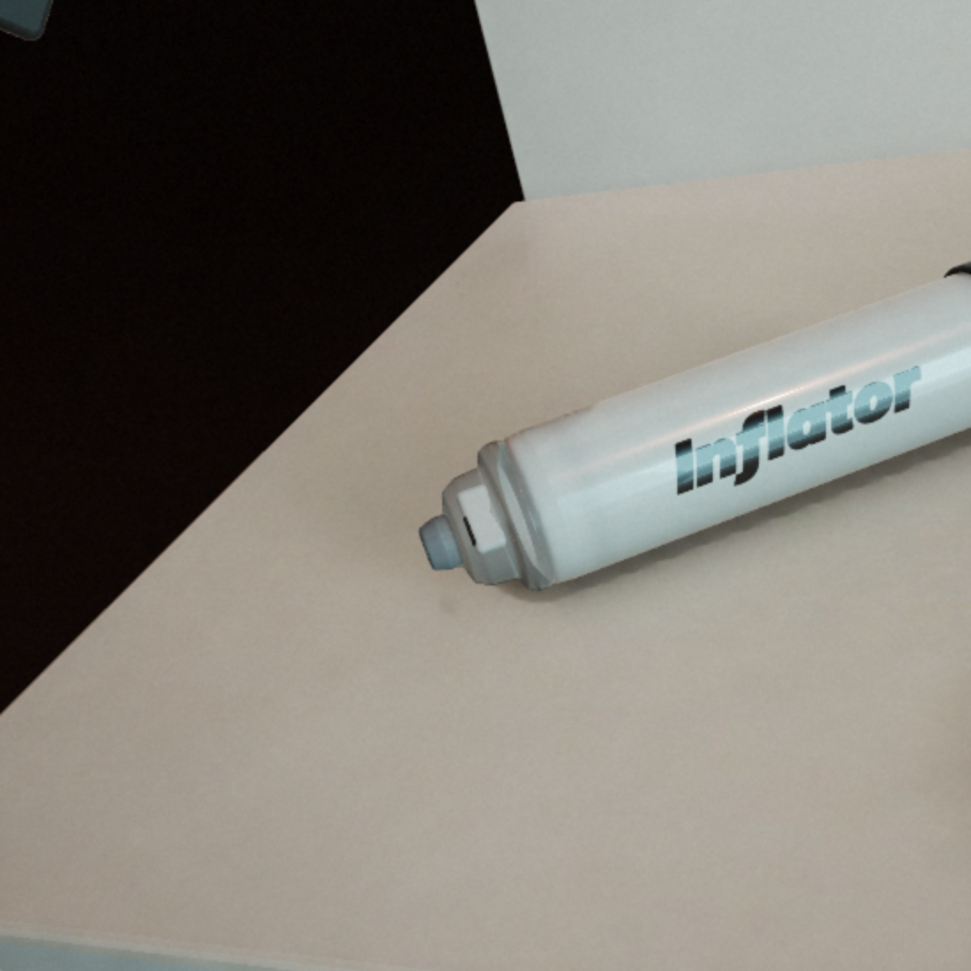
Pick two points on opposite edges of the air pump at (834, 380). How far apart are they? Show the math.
Physical size ≈ 3.4 cm
Edge pixels: (814, 325), (867, 466)
Apparent size = √((867 − 814)² + (466 − 325)²) = 151 px
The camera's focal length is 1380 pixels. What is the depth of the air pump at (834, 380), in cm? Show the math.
Depth = focal length × physical size / apparent size = 1380 × 3.4 / 151 = 31.1 cm
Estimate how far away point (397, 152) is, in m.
1.15
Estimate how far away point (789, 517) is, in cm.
31.1
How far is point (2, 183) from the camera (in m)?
1.29
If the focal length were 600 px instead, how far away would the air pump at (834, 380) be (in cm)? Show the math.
Depth = focal length × physical size / apparent size = 600 × 3.4 / 151 = 13.5 cm
